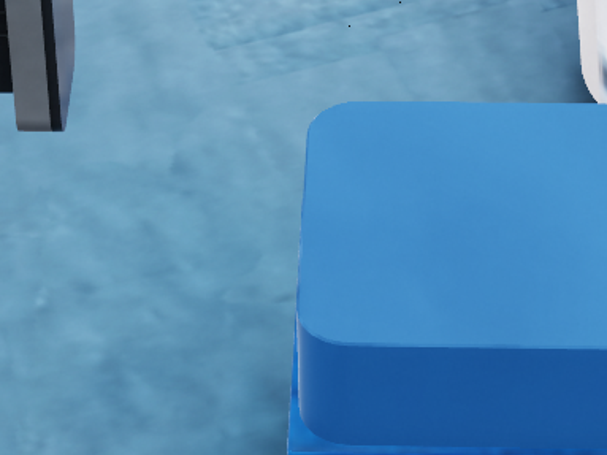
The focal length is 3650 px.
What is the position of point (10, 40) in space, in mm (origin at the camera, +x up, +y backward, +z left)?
(27, -517, 42)

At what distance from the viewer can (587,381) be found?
0.589 m

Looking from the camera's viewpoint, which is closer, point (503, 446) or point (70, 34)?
point (70, 34)

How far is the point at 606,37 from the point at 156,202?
0.306 feet

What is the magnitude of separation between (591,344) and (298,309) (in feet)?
0.157

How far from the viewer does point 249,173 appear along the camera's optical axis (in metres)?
0.713

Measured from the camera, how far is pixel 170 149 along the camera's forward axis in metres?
0.719

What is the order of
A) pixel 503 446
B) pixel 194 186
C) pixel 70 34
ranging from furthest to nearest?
pixel 194 186 > pixel 503 446 > pixel 70 34

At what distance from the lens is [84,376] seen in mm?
670

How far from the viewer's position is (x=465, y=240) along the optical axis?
60.4 cm

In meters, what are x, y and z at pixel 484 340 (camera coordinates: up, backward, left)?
(-0.018, -0.586, -0.029)

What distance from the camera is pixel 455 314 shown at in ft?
1.938

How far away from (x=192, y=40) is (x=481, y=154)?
137mm

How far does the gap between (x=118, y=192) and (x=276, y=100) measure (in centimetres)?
4.1

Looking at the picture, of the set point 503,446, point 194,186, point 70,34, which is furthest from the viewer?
point 194,186

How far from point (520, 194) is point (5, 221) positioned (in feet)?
0.429

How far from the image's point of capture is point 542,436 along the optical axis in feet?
1.962

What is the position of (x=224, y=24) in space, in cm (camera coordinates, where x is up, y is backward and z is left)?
(4.2, -74.8, 1.6)

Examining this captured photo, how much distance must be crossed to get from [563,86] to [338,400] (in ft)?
0.509

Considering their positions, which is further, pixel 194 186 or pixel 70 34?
pixel 194 186

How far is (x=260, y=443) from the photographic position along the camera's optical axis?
657 millimetres

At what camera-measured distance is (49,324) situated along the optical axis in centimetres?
68.1

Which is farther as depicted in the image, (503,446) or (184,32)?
(184,32)
